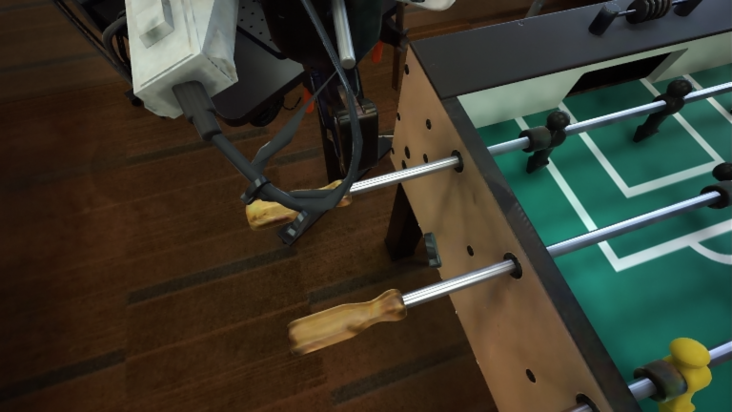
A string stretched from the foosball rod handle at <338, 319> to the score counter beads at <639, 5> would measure 0.616m.
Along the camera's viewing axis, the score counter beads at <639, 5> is 0.478m out.
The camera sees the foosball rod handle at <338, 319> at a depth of 0.323m.
